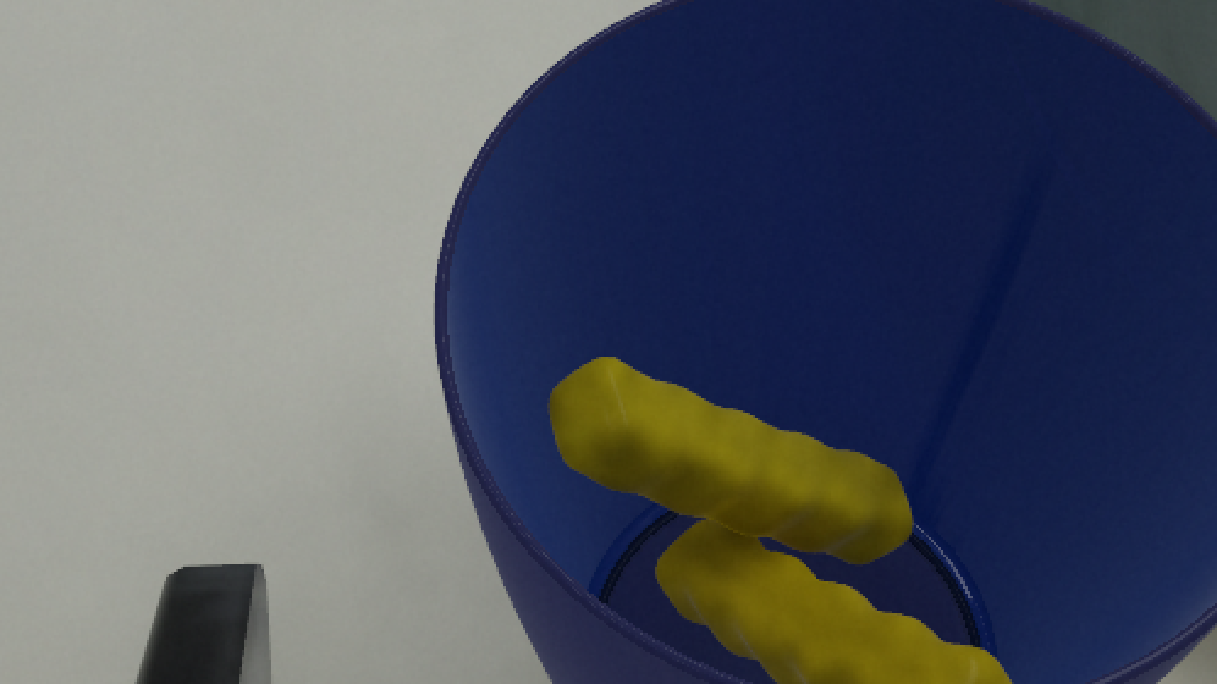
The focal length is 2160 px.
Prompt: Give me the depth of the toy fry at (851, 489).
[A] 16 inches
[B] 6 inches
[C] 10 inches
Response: C

